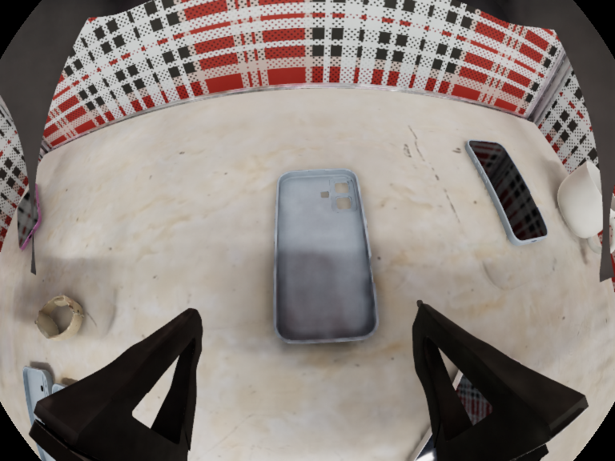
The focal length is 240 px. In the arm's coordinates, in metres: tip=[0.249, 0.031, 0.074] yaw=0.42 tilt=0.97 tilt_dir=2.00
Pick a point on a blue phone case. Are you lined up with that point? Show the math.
Blue phone case: pixel (309, 240)
Spot straight below the gripper: (308, 335)
Offset right in the picture ≈ 0.001 m
Offset up in the picture ≈ 0.075 m
Picture right, in the arm's axes = (cos(yaw), sin(yaw)) = (cos(0.42), sin(0.42)) = (0.913, 0.408)
Picture up, in the arm's axes = (-sin(yaw), cos(yaw)) = (-0.408, 0.913)
Move = offset right * picture right + offset up * picture up = 0.001 * (0.913, 0.408) + 0.075 * (-0.408, 0.913) = (-0.030, 0.069) m
Goal = tip + move = (0.249, 0.031) + (-0.030, 0.069) = (0.219, 0.100) m
Distance to move = sqrt((-0.030)^2 + 0.069^2) = 0.075 m
Lined up (within 0.02 m)? 0.075 >= 0.02, so no
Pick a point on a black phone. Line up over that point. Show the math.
Black phone: pixel (507, 190)
Spot straight below the gripper: (308, 335)
Offset right in the picture ≈ 0.234 m
Offset up in the picture ≈ 0.132 m
Picture right, in the arm's axes = (cos(yaw), sin(yaw)) = (cos(0.42), sin(0.42)) = (0.913, 0.408)
Picture up, in the arm's axes = (-sin(yaw), cos(yaw)) = (-0.408, 0.913)
Move = offset right * picture right + offset up * picture up = 0.234 * (0.913, 0.408) + 0.132 * (-0.408, 0.913) = (0.160, 0.216) m
Goal = tip + move = (0.249, 0.031) + (0.160, 0.216) = (0.409, 0.247) m
Distance to move = sqrt(0.160^2 + 0.216^2) = 0.269 m
Already lined up (within 0.02 m)? 0.269 >= 0.02, so no
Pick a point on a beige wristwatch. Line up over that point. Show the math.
Beige wristwatch: pixel (49, 306)
Spot straight below the gripper: (308, 335)
Offset right in the picture ≈ -0.283 m
Offset up in the picture ≈ -0.013 m (measured in the arm's xy plane; from this camera angle, the point appears above the landing spot)
Picture right, in the arm's axes = (cos(yaw), sin(yaw)) = (cos(0.42), sin(0.42)) = (0.913, 0.408)
Picture up, in the arm's axes = (-sin(yaw), cos(yaw)) = (-0.408, 0.913)
Move = offset right * picture right + offset up * picture up = -0.283 * (0.913, 0.408) + (-0.013) * (-0.408, 0.913) = (-0.253, -0.127) m
Goal = tip + move = (0.249, 0.031) + (-0.253, -0.127) = (-0.004, -0.096) m
Distance to move = sqrt((-0.253)^2 + (-0.127)^2) = 0.283 m
Already lined up (within 0.02 m)? 0.283 >= 0.02, so no
